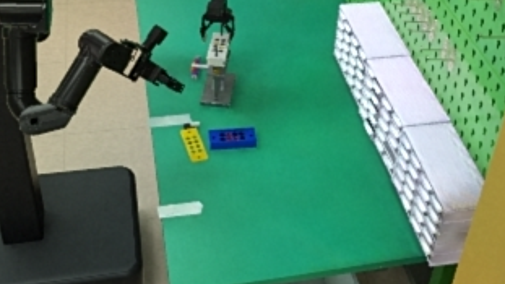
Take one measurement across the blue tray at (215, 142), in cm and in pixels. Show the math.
Physical size ≈ 14.9 cm
Edge pixels: (209, 140), (256, 137)
Size in pixels = sqrt((256 - 209)^2 + (140 - 137)^2) = 47 px
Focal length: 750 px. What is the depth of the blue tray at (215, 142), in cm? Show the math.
Depth = focal length * physical size / size in pixels = 750 * 14.9 / 47 = 237.8 cm
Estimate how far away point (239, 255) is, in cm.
204.8
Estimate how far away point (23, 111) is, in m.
1.979
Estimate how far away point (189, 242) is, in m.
2.075
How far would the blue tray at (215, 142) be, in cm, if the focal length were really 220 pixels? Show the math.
Depth = focal length * physical size / size in pixels = 220 * 14.9 / 47 = 69.7 cm
